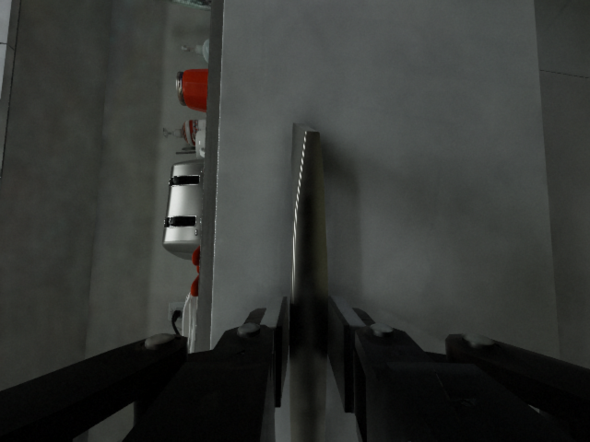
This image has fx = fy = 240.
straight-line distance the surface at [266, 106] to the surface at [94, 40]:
44.5in.
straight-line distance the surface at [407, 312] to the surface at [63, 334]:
39.6in.
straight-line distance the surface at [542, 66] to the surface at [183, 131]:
35.5in.
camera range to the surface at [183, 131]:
31.9in.
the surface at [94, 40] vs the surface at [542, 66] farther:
The surface at [94, 40].
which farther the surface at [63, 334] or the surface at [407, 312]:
The surface at [63, 334].
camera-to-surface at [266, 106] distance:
4.7in.
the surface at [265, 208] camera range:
4.5in.
